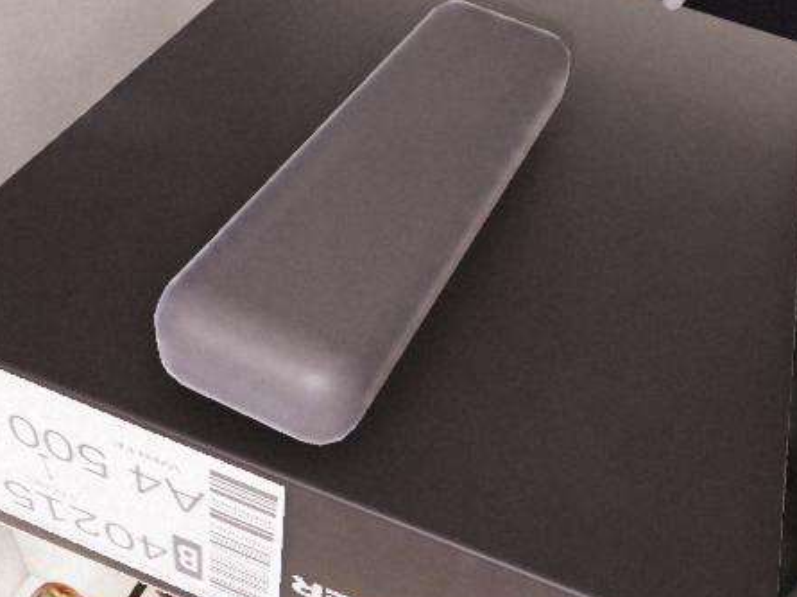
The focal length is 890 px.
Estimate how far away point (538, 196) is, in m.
0.28
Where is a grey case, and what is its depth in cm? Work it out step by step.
Location: (396, 169)
Opposite edges: (289, 159), (457, 265)
Apparent size = sqrt((457 - 289)**2 + (265 - 159)**2) = 199 px
Physical size ~ 5.1 cm
Depth = focal length * physical size / apparent size = 890 * 5.1 / 199 = 22.8 cm
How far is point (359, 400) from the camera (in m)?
0.19
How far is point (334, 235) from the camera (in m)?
0.21
